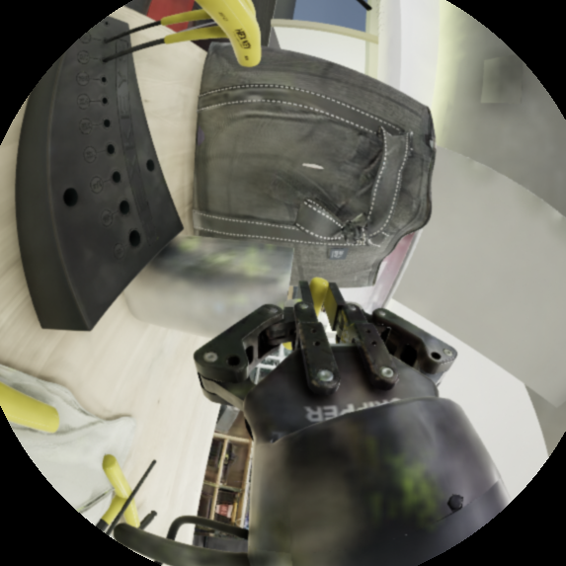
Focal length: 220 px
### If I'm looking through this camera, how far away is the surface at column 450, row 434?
Roughly 30 mm.

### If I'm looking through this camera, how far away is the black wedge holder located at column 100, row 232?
Roughly 91 mm.

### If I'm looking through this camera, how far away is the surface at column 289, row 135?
Roughly 189 mm.

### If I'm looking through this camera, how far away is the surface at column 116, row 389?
Roughly 152 mm.

